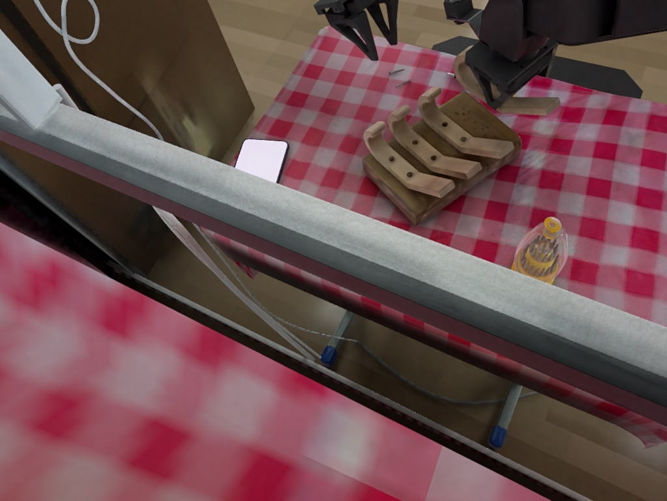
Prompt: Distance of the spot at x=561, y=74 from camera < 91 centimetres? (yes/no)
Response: no

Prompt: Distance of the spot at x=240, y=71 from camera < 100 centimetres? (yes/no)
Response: no

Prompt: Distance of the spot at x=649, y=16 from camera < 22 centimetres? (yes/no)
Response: no

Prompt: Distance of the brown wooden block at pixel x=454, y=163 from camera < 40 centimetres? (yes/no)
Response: no

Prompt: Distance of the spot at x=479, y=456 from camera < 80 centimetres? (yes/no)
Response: no

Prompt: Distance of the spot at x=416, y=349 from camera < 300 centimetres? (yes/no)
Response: yes

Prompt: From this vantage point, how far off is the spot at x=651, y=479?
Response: About 119 centimetres.

